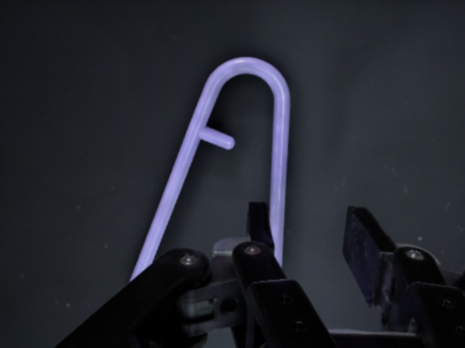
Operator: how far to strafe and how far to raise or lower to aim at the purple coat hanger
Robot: 4.0 cm to the left; 4.1 cm up.
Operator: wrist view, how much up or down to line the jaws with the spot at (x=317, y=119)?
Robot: 3.7 cm up.
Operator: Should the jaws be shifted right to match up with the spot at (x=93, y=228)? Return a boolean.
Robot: False
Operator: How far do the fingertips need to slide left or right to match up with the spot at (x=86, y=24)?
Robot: 8.8 cm to the left.
